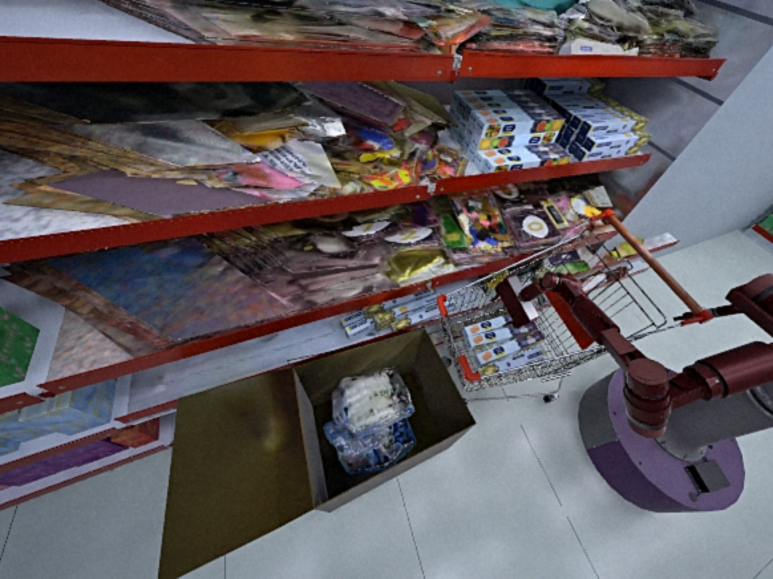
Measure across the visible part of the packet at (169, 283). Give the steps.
Actual size ≈ 26.7 cm
Edge pixels: (146, 322), (196, 240)
Size in the image = √((196 − 146)² + (322 − 240)²) = 96 px
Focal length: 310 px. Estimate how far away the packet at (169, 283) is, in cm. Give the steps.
Depth = focal length × actual size ÷ size in the image = 310 × 26.7 ÷ 96 = 86.2 cm
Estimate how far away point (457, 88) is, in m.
1.24
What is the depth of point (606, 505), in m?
1.34
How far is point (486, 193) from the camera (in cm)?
123.8
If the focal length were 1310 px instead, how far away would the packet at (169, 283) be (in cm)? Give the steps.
Depth = focal length × actual size ÷ size in the image = 1310 × 26.7 ÷ 96 = 364.3 cm
